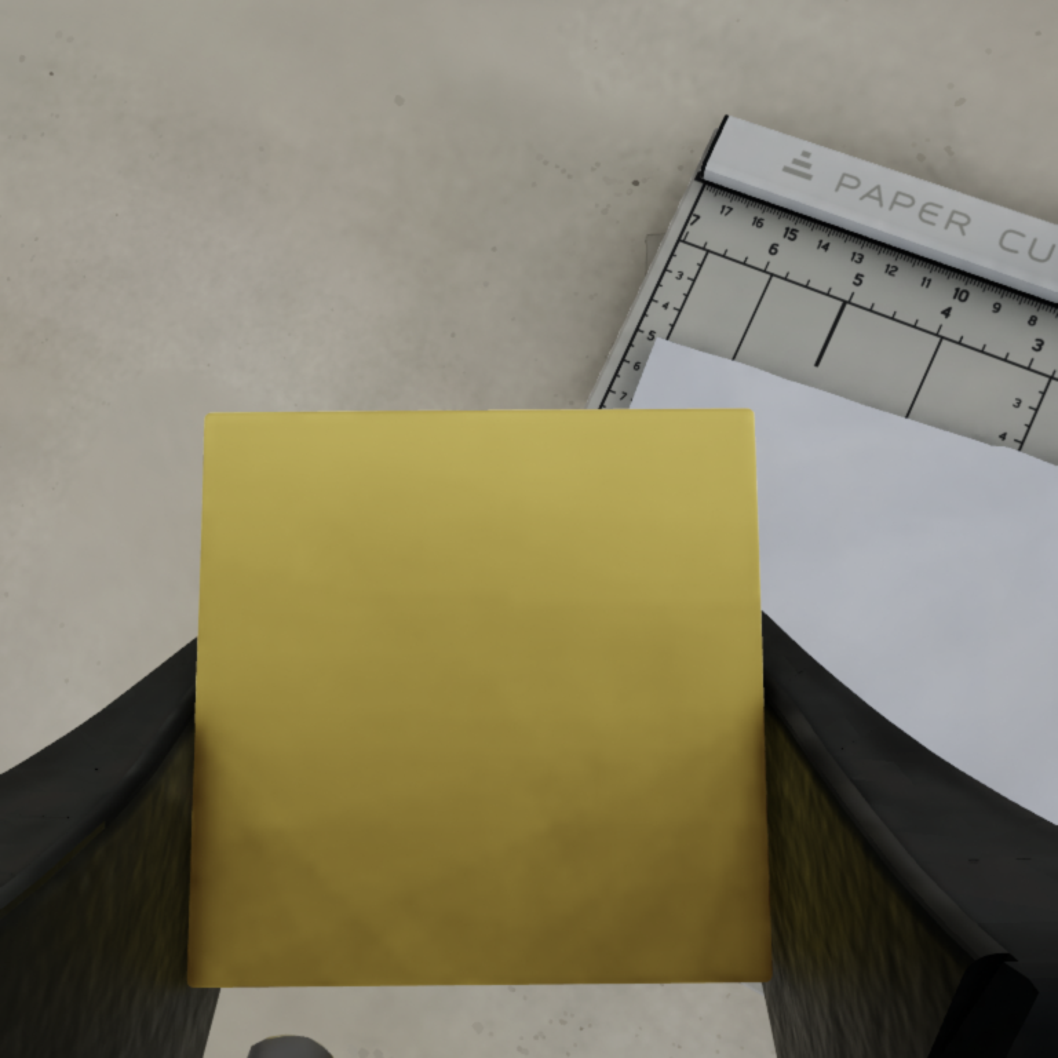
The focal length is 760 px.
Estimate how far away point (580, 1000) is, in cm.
24.1
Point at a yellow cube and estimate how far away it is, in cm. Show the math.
Location: (466, 814)
Edge pixels: (474, 410), (480, 984)
Apparent size = sqrt((480 - 474)**2 + (984 - 410)**2) = 574 px
Actual size ~ 6.0 cm
Depth = focal length * actual size / apparent size = 760 * 6.0 / 574 = 7.9 cm
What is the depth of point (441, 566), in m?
0.082
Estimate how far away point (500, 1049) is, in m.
0.243
